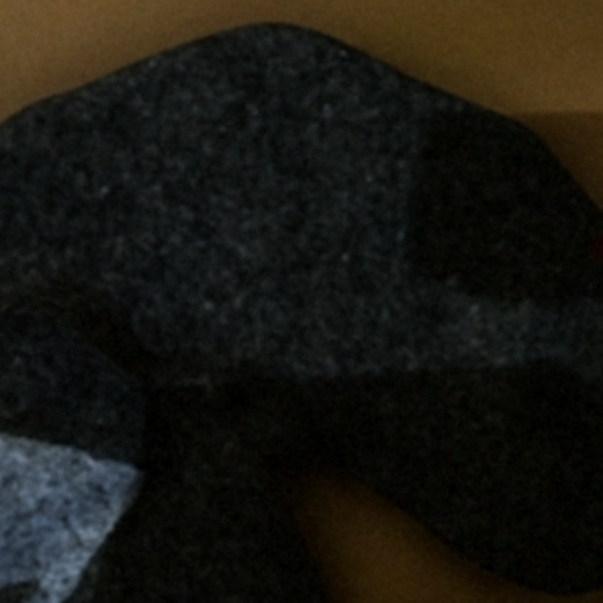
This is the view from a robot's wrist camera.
Operator: Not the pixel distance, the real one: how far is the spot at pixel 573,323 from the spot at pixel 585,270? In millimeters, please. Digits only.
Robot: 9
Operator: I want to know how far the spot at pixel 103,522 is from the spot at pixel 368,528. In millimeters, please. Digits only.
Robot: 47
Operator: So how far away from us is the spot at pixel 538,583 in this picture? In millimeters, please. Digits only.
Robot: 151
Operator: At what distance from the camera does the spot at pixel 90,164 appear? In millimeters, please. Digits only.
Robot: 133
Operator: Length of the straight line joining the spot at pixel 107,266 and the spot at pixel 90,164? In millimeters, please. Digits only.
Robot: 16
